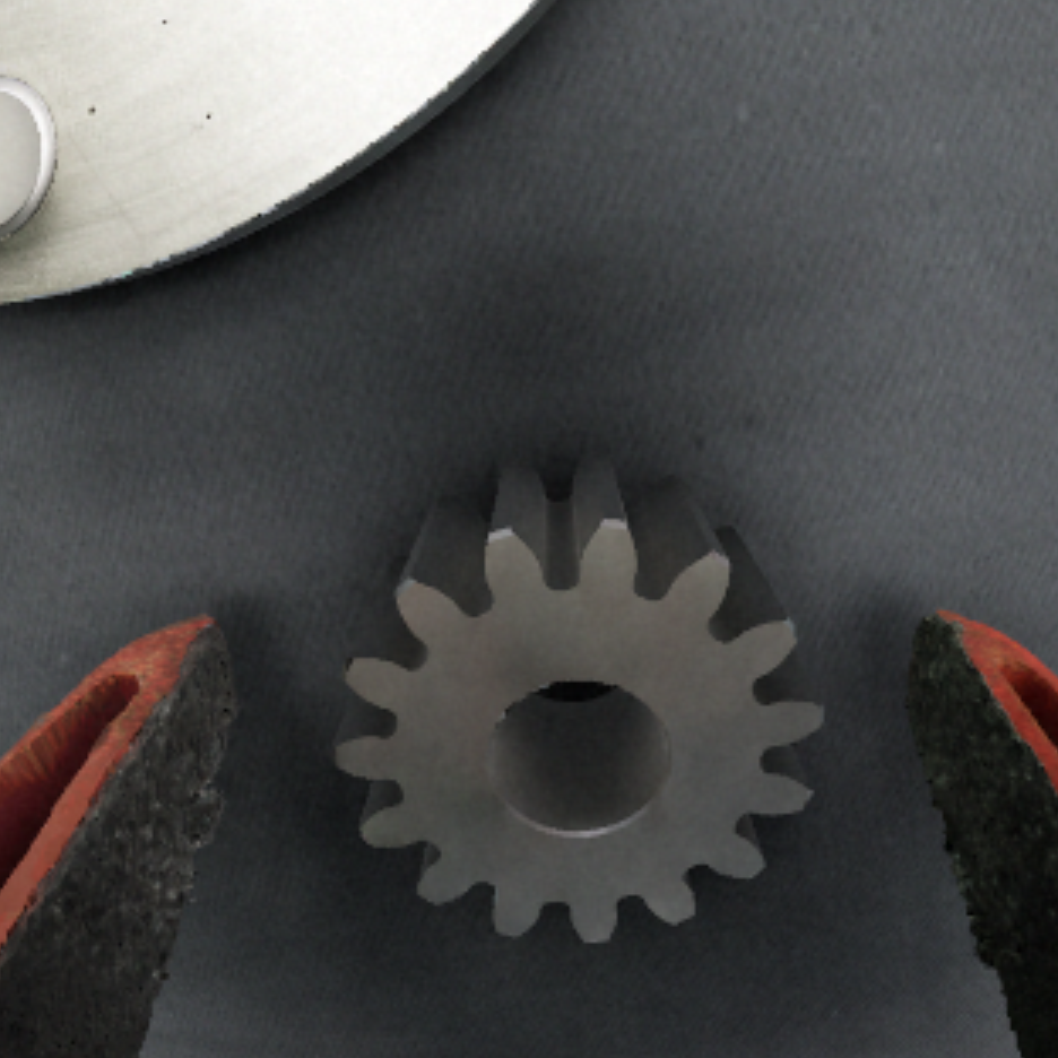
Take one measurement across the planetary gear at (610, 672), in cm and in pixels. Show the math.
Real size ≈ 4.3 cm
Edges: (424, 859), (742, 541)
Size in the image = √((742 - 424)² + (859 - 541)²) = 450 px
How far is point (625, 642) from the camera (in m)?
0.074
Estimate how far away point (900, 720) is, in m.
0.105
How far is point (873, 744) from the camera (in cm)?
10.7
